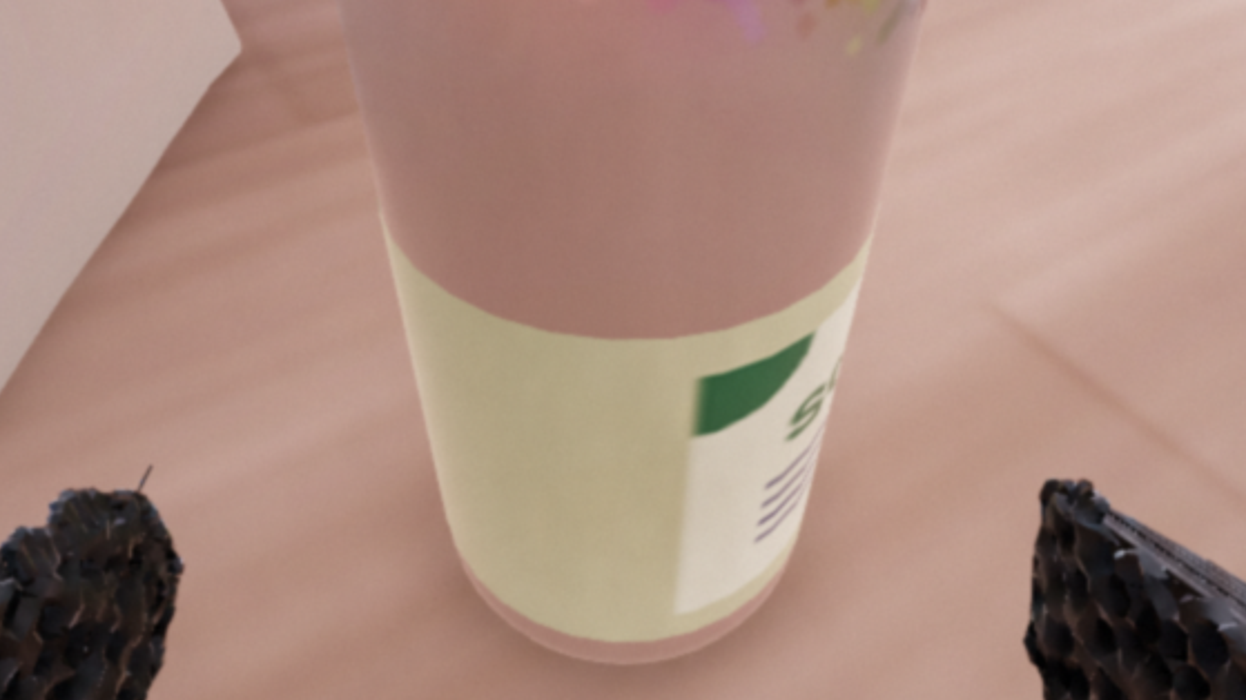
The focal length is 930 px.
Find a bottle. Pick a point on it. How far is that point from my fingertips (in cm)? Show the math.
Where the fingertips would meet: pixel (597, 534), depth ≈ 9.8 cm
Bottle: pixel (714, 18), depth ≈ 7.3 cm
Forward = object depth - fingertip depth = 7.3 - 9.8 = -2.5 cm
Right of the fingertips ≈ 1.0 cm
Down from the fingertips ≈ -4.8 cm
Straight-line distance = √(forward² + right² + down²) = √((-2.5)² + 1.0² + (-4.8)²) = 5.5 cm
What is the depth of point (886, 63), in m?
0.086
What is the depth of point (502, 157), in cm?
8.3
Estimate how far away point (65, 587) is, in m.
0.080
